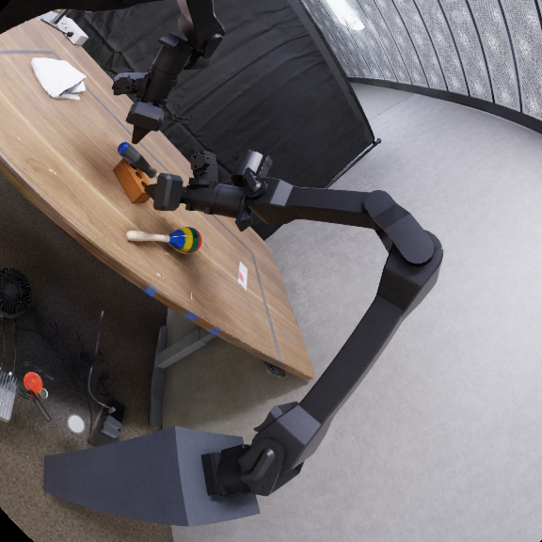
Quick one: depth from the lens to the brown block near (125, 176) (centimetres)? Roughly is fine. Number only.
47
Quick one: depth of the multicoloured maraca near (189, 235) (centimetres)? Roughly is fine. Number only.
53
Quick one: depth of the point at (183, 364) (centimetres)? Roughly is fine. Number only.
126
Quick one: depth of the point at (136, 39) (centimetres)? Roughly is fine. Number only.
64
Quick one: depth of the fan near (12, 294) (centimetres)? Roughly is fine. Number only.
69
